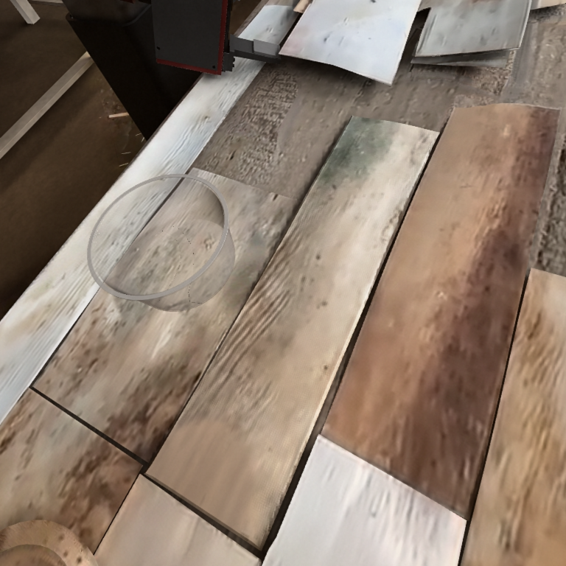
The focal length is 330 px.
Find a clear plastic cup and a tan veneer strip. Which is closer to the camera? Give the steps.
Clear plastic cup: pixel (200, 272), depth ≈ 25.9 cm
Tan veneer strip: pixel (322, 251), depth ≈ 31.4 cm
Depths: 25.9 < 31.4
Closer: clear plastic cup
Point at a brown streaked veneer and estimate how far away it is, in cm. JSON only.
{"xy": [469, 214], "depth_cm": 30.3}
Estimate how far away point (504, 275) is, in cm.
27.5
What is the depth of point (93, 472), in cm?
26.4
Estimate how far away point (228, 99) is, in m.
0.441
